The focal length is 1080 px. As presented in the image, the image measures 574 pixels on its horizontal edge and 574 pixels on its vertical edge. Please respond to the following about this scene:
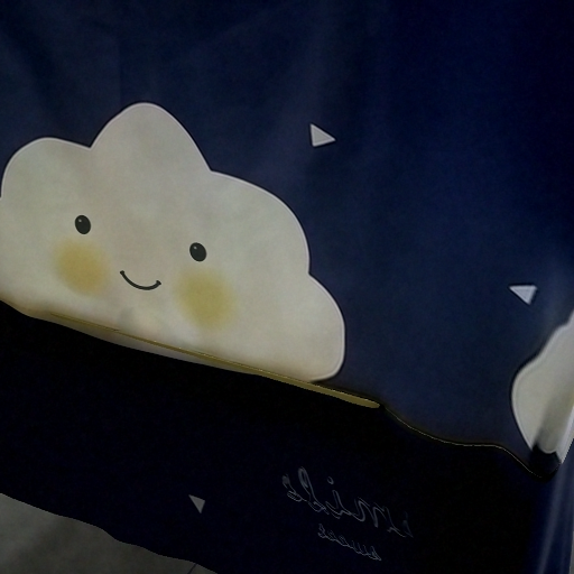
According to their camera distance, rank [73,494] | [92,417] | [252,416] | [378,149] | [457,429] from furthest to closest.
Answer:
[73,494]
[92,417]
[252,416]
[457,429]
[378,149]

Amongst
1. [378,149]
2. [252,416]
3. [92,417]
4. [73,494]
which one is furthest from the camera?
[73,494]

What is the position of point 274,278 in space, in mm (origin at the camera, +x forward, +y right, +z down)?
(1053, -13, -8)

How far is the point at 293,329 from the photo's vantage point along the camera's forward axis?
3.507 feet

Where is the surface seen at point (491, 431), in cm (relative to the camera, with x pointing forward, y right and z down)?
(101.1, 19.1, 13.4)

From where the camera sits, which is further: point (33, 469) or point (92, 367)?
point (33, 469)

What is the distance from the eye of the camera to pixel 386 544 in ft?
3.724

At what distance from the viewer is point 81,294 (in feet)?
3.830

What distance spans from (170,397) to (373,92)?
1.425ft

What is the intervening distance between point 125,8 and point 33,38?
0.342ft

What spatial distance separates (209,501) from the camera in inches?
48.35

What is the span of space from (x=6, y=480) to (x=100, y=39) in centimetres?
61.5

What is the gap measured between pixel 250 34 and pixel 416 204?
207 millimetres

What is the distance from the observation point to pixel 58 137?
1.084 m

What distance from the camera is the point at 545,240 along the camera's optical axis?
2.844 ft

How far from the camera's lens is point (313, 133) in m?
0.964

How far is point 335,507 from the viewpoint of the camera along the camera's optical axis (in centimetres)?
115.0

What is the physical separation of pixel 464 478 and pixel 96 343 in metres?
0.424

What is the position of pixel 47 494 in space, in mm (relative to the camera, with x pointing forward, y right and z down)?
(1347, -297, 258)

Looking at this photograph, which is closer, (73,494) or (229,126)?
(229,126)

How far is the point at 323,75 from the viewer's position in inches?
36.65

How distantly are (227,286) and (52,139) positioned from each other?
0.230 meters

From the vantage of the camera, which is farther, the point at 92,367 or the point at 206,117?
the point at 92,367
